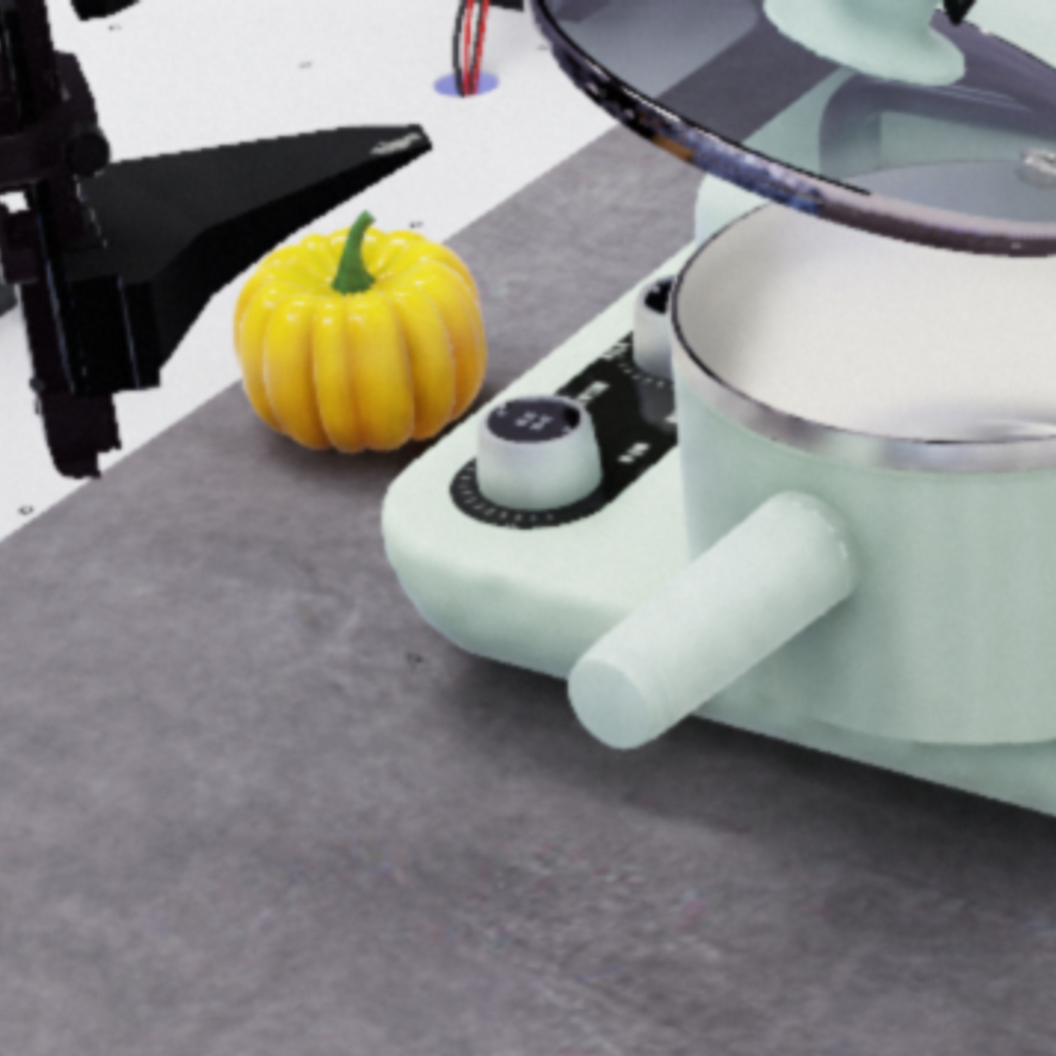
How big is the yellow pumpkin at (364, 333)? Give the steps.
True size ≈ 7.8 cm
Edge pixels: (242, 375), (478, 296)
Size in pixels = √((478 - 242)² + (375 - 296)²) = 249 px
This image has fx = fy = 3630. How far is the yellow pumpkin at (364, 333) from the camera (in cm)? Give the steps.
Depth = focal length · true size / size in pixels = 3630 · 7.8 / 249 = 113.7 cm
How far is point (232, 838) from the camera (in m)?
0.986
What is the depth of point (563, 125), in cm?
135.8
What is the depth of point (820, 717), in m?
0.924
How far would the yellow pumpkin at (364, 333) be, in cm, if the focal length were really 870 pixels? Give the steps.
Depth = focal length · true size / size in pixels = 870 · 7.8 / 249 = 27.3 cm
